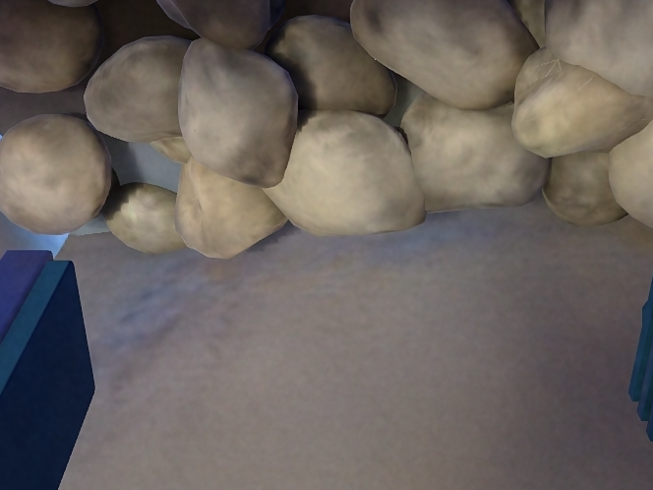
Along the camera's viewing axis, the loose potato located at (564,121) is 27 cm out.
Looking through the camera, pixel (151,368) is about 36 cm away.
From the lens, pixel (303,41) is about 30 cm away.
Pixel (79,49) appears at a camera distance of 35 cm.
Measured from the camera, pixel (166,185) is 41 cm away.
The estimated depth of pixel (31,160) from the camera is 36 cm.
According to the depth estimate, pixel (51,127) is 37 cm from the camera.
